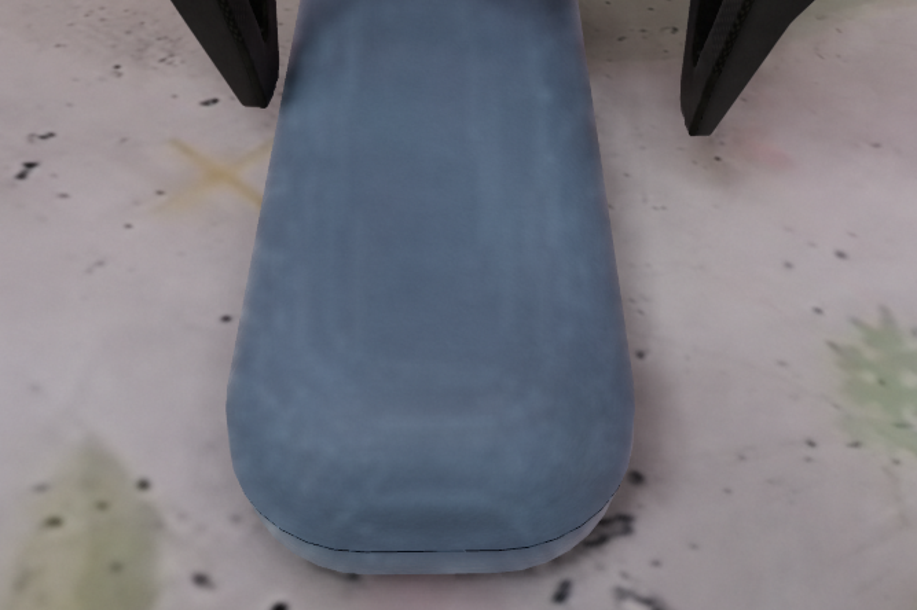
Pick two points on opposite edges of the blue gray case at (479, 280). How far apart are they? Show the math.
Physical size ≈ 5.6 cm
Edges: (247, 280), (618, 280)
Apparent size = 618 - 247 = 371 px
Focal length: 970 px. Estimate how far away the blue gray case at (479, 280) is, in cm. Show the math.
Distance from the camera = focal length × physical size / apparent size = 970 × 5.6 / 371 = 14.6 cm
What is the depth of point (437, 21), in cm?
18.2
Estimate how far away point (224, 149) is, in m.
0.209
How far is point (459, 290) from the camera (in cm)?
13.8
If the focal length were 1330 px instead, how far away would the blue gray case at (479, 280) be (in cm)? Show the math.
Distance from the camera = focal length × physical size / apparent size = 1330 × 5.6 / 371 = 20.1 cm
